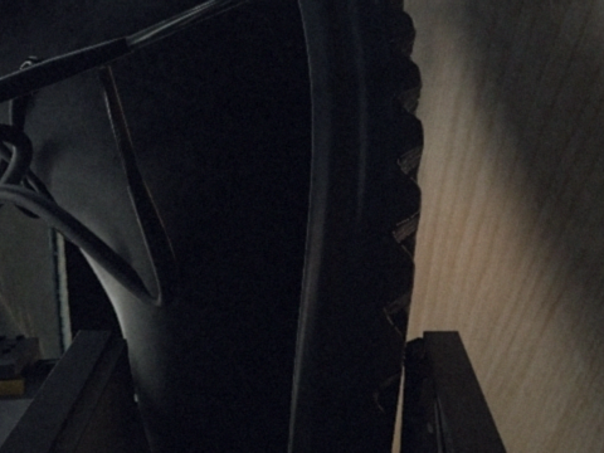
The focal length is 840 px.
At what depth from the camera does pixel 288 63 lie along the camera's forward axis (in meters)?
0.144

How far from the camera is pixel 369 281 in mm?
129

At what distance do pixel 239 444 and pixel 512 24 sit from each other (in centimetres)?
12.8

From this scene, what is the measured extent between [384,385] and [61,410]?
0.050 m

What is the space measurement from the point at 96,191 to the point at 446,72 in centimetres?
14.4

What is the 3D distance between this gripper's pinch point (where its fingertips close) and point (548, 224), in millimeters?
92

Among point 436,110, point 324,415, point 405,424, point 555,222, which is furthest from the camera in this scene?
point 436,110

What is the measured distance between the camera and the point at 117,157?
5.89 inches

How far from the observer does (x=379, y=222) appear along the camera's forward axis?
13.0 cm

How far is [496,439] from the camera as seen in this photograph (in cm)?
11.9

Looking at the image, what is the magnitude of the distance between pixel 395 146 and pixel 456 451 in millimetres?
47

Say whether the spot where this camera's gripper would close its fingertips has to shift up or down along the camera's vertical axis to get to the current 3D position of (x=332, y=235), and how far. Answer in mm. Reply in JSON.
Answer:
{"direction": "up", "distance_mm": 31}

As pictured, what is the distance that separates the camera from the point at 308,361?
0.419 feet

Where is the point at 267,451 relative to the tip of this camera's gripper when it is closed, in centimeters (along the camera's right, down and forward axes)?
(0.0, 0.2, -2.6)

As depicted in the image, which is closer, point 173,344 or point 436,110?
point 173,344

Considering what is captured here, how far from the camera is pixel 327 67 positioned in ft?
0.456

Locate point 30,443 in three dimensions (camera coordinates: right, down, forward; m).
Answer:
(-0.039, 0.031, 0.120)

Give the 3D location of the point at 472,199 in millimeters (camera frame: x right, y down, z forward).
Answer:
(54, -9, 266)

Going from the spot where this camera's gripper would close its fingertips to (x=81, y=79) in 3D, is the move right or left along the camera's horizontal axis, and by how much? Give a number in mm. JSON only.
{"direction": "left", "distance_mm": 35}

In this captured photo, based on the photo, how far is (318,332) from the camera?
0.128m

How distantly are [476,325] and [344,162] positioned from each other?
17.1 cm

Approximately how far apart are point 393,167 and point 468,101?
0.127 metres

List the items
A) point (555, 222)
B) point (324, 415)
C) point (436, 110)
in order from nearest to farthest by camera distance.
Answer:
1. point (324, 415)
2. point (555, 222)
3. point (436, 110)

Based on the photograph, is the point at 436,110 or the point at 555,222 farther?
the point at 436,110

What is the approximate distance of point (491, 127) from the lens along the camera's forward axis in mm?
236

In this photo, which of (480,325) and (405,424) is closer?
(405,424)

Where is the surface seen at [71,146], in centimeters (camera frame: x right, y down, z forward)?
(-4.4, -1.5, 16.1)
